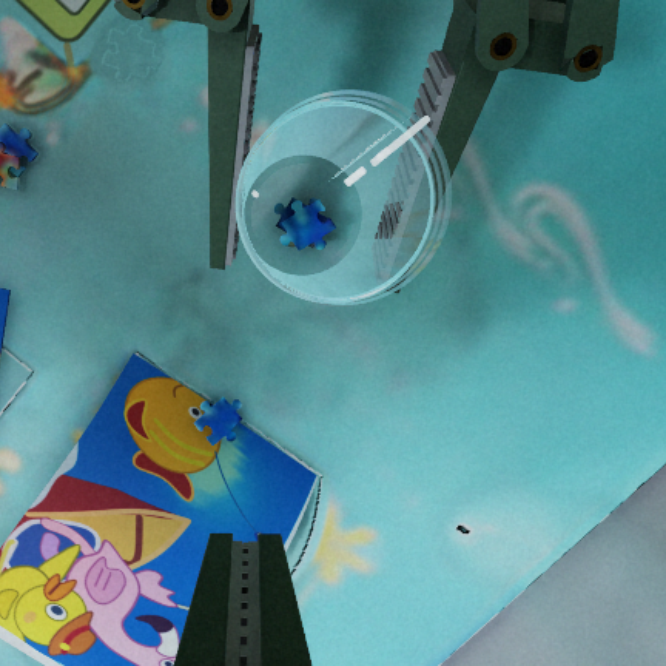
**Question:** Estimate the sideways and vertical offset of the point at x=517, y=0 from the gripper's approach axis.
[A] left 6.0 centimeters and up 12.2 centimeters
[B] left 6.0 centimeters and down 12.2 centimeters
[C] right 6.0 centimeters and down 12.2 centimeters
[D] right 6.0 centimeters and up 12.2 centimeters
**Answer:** D

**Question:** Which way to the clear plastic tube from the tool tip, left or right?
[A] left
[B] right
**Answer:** B

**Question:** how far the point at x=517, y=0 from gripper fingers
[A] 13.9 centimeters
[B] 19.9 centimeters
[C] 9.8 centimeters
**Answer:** A

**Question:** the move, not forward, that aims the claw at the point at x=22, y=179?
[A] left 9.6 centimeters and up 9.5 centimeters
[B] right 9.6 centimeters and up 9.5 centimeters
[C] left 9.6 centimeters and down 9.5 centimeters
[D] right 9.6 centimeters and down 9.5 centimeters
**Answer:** A

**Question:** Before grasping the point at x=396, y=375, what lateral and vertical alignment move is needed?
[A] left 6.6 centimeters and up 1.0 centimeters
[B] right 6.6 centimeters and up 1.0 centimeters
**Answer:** B

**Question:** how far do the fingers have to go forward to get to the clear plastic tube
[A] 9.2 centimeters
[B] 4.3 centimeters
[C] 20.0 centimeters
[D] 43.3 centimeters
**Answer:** A

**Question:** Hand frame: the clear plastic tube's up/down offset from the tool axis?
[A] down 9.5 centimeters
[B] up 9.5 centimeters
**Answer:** B

